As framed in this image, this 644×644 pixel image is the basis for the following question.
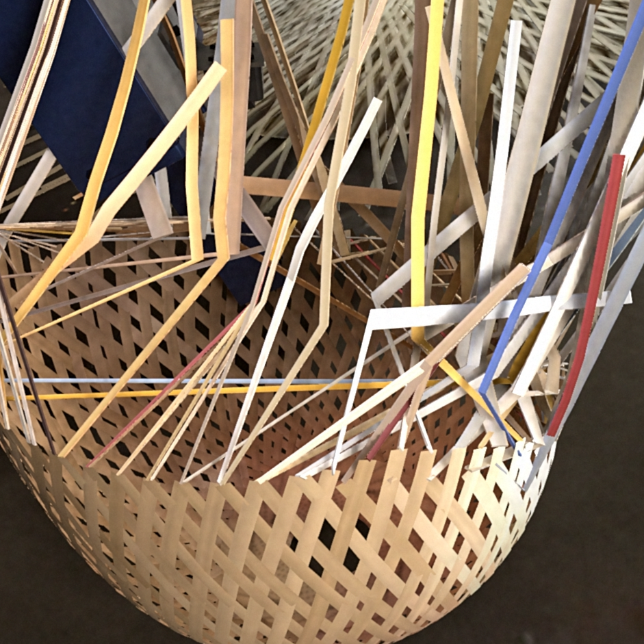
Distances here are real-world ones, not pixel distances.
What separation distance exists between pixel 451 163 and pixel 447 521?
29.7cm

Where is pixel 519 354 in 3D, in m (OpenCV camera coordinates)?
(0.069, 0.011, 0.400)

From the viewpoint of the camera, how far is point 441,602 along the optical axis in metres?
0.420

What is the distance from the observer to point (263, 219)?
1.586 feet

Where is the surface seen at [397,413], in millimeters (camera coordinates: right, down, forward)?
(24, 28, 358)

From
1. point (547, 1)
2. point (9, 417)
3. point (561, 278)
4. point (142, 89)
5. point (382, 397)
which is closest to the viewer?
point (382, 397)

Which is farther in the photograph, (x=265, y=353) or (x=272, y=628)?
(x=272, y=628)

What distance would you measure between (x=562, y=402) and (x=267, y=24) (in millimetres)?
618

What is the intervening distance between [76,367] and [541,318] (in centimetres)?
23.0

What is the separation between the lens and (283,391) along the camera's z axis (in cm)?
35.3

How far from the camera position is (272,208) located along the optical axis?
756 millimetres

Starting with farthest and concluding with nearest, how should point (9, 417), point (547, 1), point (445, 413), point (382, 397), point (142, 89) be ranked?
point (547, 1), point (445, 413), point (9, 417), point (142, 89), point (382, 397)

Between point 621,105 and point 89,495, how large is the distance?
0.211 metres

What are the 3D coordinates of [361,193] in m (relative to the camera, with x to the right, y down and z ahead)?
(0.017, -0.055, 0.494)

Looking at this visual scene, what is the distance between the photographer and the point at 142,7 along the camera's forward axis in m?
0.394

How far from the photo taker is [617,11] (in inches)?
32.72

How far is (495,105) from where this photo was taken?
775 mm

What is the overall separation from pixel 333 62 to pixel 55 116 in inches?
4.13

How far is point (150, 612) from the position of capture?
43.5cm

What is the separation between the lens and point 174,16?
0.521 meters

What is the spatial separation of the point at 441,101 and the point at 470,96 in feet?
1.310

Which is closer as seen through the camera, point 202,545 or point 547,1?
point 202,545

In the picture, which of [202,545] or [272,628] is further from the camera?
[272,628]
